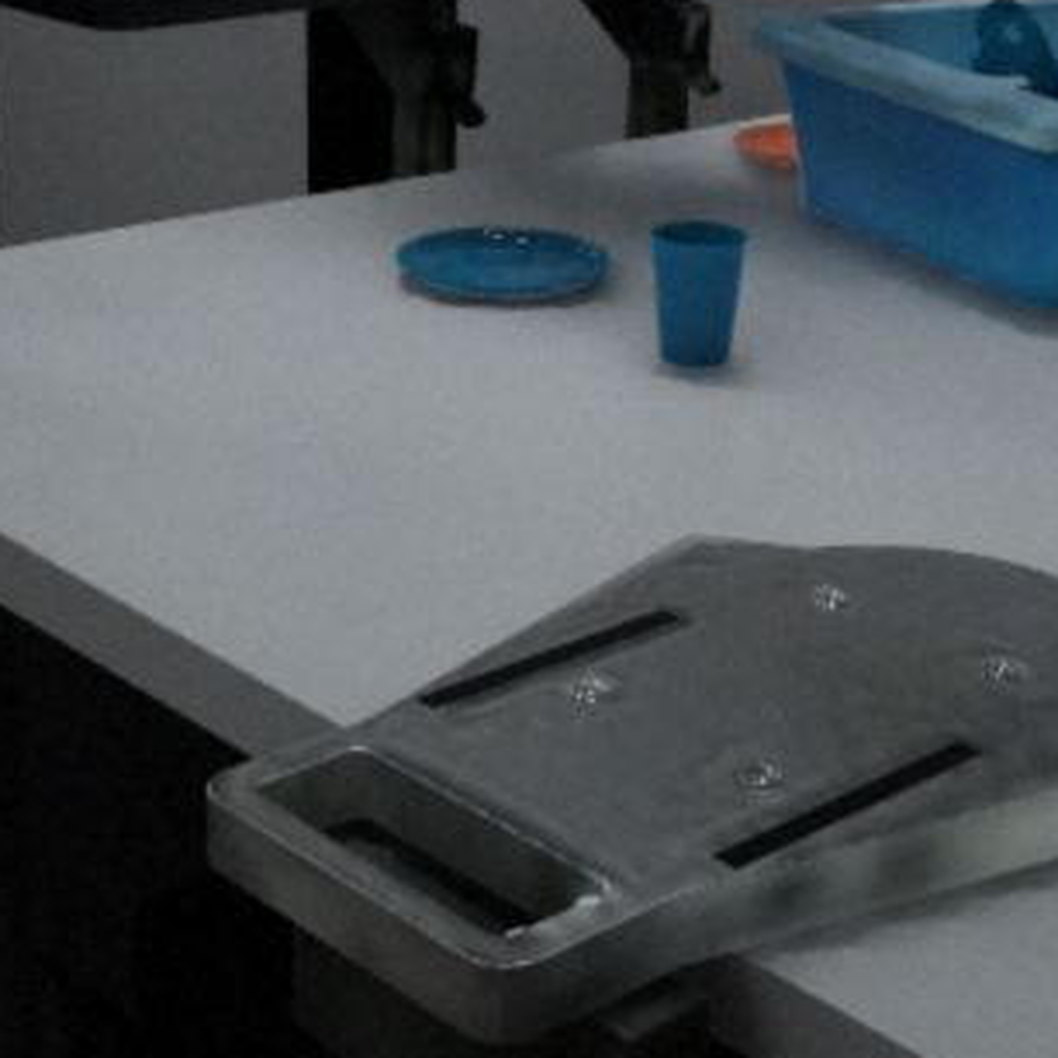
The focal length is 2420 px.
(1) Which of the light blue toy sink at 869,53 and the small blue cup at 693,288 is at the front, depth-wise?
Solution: The small blue cup
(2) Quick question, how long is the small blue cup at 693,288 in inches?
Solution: 2.5 in
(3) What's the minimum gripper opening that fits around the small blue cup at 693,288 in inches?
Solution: 1.4 in
